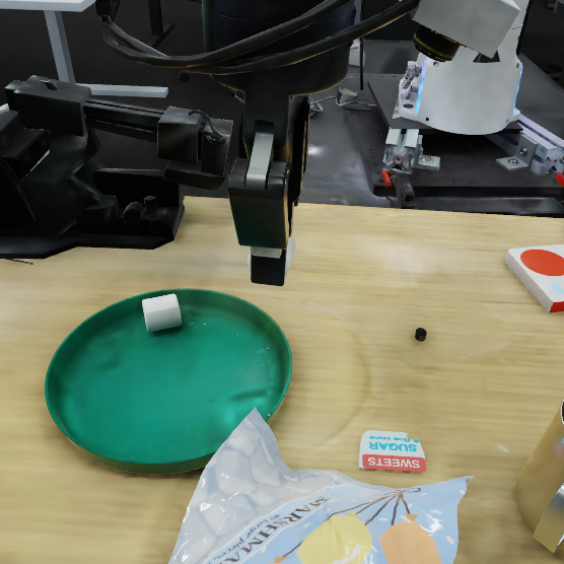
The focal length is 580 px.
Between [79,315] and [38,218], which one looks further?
[38,218]

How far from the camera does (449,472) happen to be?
393 mm

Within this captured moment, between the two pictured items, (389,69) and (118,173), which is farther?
(389,69)

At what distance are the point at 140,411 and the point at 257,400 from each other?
8.7cm

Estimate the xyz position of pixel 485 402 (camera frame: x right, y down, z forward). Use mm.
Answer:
(158, 93, 443)

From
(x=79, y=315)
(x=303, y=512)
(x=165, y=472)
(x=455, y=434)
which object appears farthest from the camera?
(x=79, y=315)

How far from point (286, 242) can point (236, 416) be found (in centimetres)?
16.7

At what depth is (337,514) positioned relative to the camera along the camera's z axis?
0.29m

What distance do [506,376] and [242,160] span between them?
0.30 meters

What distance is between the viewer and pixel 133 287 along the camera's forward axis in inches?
21.80

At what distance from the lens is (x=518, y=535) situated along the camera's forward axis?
356mm

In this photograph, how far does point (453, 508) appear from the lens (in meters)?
0.30

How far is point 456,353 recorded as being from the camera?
486 mm

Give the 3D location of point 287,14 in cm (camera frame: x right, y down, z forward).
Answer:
(0.2, -11.7, 25.6)

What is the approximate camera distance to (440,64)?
814mm

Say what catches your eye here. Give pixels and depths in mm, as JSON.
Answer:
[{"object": "white abc book", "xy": [563, 291], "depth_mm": 536}]

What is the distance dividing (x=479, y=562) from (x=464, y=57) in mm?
664

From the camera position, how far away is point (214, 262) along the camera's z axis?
1.932 ft
